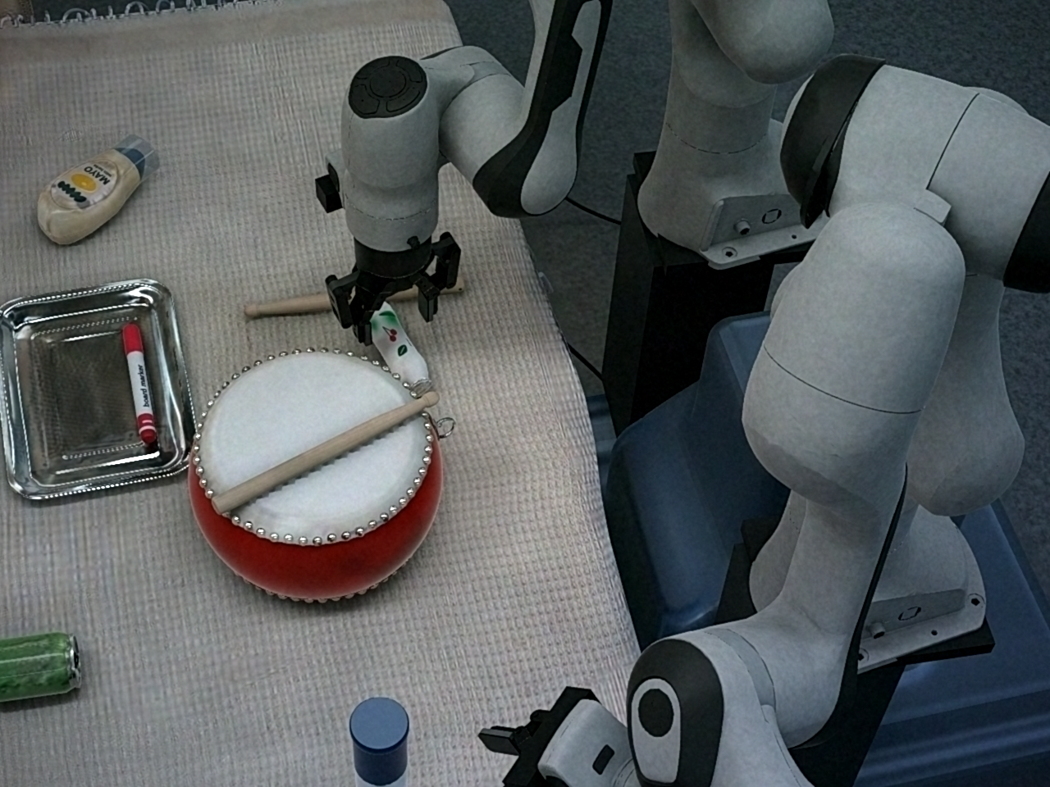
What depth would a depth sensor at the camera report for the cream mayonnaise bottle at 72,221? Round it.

2.0 m

